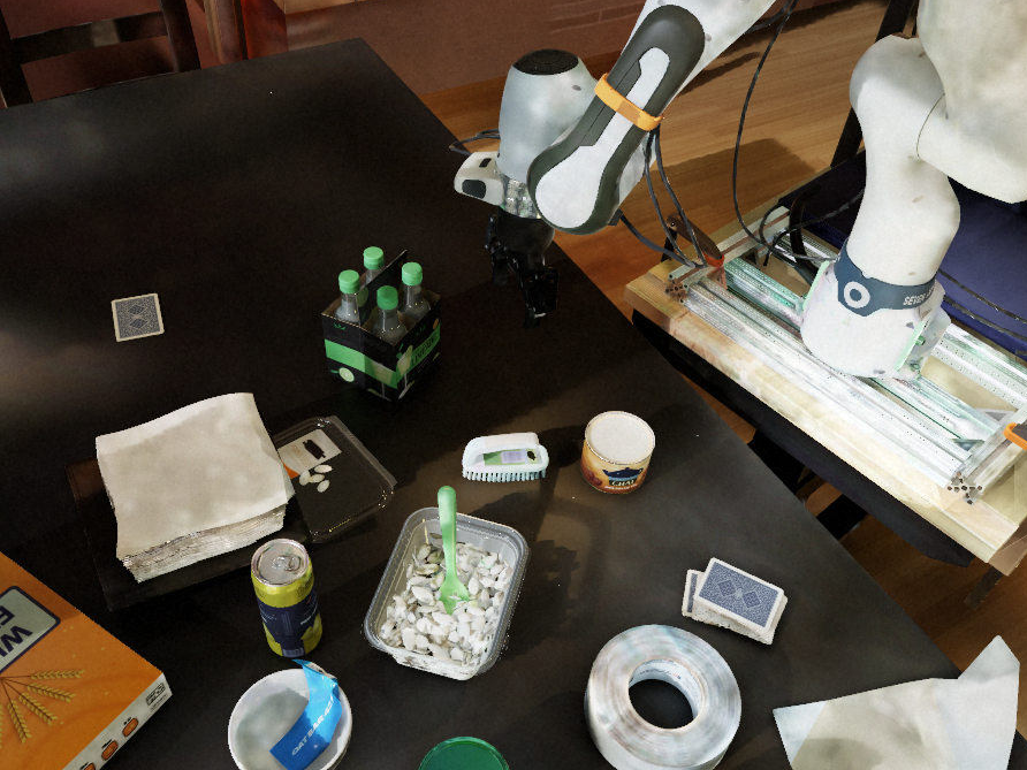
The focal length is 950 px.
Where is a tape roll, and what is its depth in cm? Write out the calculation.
Location: (607, 700)
Opposite edges: (590, 670), (732, 740)
Apparent size = √((732 − 590)² + (740 − 670)²) = 158 px
Actual size ≈ 15.3 cm
Depth = focal length × actual size ÷ apparent size = 950 × 15.3 ÷ 158 = 92.0 cm
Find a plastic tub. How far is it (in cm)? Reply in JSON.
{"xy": [423, 518], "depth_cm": 106.5}
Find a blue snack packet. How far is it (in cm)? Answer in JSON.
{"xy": [312, 732], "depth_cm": 92.6}
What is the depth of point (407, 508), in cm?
114.8
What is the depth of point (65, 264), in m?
1.408
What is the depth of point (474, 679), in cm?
100.3
